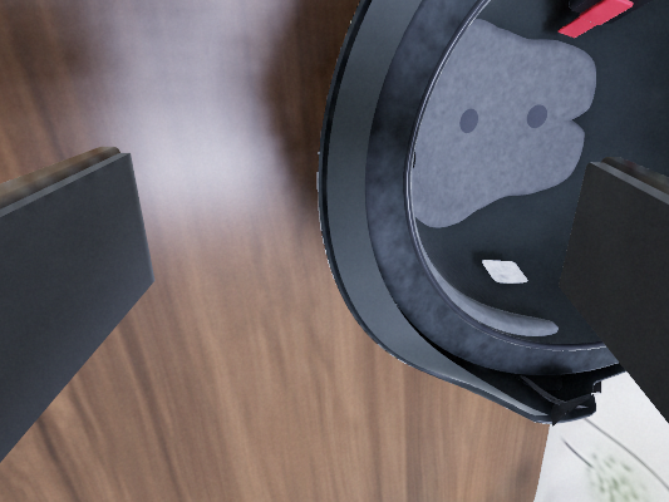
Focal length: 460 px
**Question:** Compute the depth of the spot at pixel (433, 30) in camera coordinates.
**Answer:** roughly 135mm

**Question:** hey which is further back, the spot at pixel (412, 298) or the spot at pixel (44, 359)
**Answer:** the spot at pixel (412, 298)

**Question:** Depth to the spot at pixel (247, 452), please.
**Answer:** roughly 327mm

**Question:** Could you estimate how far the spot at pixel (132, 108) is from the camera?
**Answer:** roughly 219mm

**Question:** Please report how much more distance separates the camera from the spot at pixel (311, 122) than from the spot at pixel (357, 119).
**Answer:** roughly 111mm

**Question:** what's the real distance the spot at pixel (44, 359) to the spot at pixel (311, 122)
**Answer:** roughly 200mm

